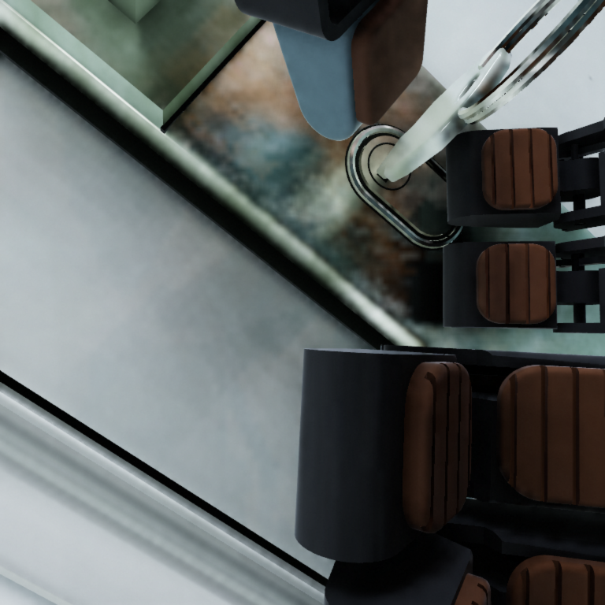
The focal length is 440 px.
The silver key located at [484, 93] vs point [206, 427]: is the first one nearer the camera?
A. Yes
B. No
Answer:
A.
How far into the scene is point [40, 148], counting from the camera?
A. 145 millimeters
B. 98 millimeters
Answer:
B.
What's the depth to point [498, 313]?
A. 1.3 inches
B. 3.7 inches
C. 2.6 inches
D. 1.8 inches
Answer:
B.
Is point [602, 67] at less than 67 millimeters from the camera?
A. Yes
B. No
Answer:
B.
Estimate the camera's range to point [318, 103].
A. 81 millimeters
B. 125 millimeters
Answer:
A.
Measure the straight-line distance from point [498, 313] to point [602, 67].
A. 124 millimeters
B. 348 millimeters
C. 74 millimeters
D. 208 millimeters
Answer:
A.
